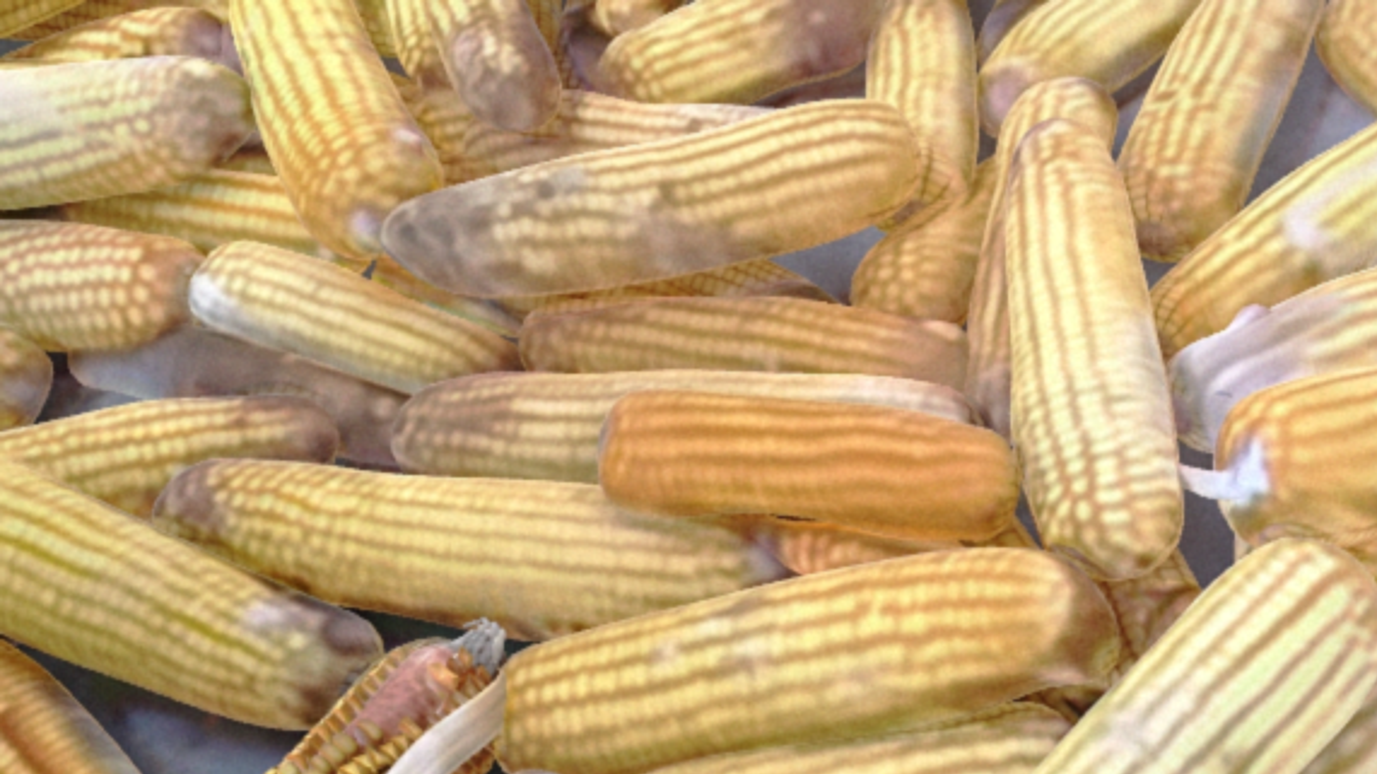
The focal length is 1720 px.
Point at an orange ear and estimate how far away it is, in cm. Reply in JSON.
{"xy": [968, 466], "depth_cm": 53.9}
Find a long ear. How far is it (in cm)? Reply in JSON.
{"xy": [922, 661], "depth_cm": 50.7}
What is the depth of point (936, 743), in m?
0.52
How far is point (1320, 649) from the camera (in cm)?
48.6
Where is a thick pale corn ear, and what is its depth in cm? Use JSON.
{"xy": [141, 143], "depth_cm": 63.2}
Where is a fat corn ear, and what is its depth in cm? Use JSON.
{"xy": [249, 649], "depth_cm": 53.8}
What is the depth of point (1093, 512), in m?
0.52
